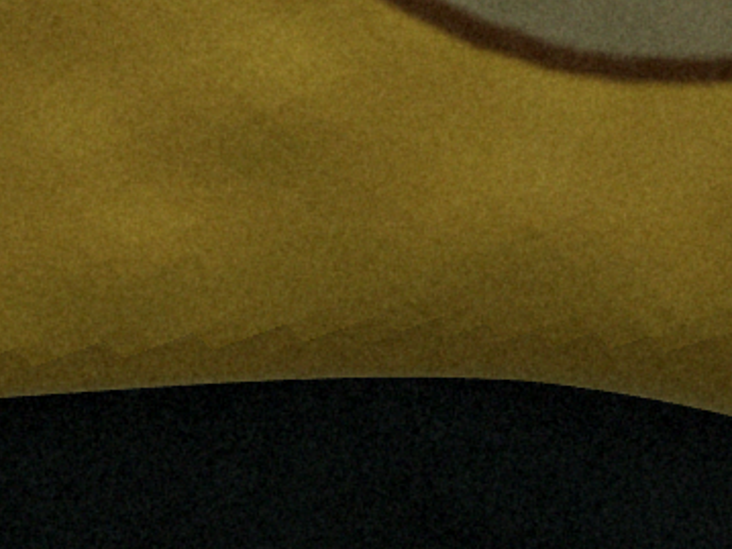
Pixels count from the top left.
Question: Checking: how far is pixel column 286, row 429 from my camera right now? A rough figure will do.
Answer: ~15 centimeters

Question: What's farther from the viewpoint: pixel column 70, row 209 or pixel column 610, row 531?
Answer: pixel column 610, row 531

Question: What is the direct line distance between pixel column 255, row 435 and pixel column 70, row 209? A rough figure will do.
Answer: ~4 centimeters

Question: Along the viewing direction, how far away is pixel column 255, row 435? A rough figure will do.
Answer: ~15 centimeters

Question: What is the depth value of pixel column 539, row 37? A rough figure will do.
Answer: ~12 centimeters

